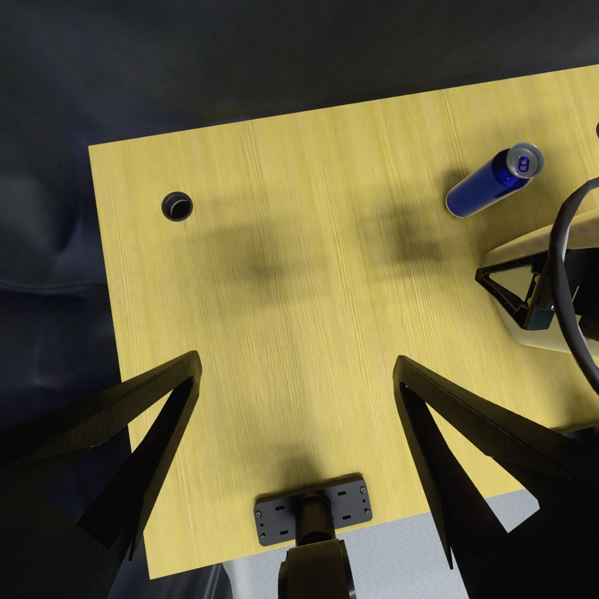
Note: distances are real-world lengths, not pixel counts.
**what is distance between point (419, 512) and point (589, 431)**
34.3 cm

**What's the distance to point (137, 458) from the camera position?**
7.0 cm

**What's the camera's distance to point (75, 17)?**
22.7 cm

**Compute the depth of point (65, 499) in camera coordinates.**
38.7 cm

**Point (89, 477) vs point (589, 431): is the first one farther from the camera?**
Yes

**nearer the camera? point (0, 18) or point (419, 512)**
Point (0, 18)

